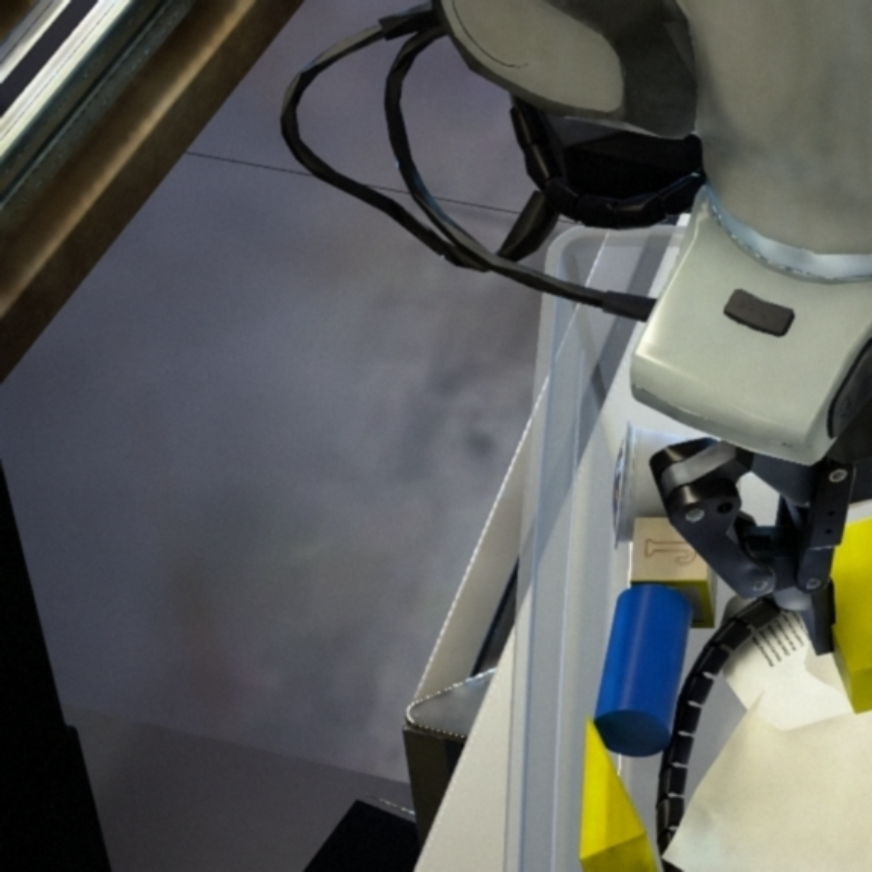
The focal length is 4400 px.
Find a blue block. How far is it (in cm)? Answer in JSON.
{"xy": [641, 663], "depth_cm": 161.7}
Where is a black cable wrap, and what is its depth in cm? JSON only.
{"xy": [682, 750], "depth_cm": 161.6}
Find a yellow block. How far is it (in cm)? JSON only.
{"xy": [616, 836], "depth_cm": 156.7}
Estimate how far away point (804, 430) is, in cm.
127.8
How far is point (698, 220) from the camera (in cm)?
131.2
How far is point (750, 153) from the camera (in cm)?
127.5
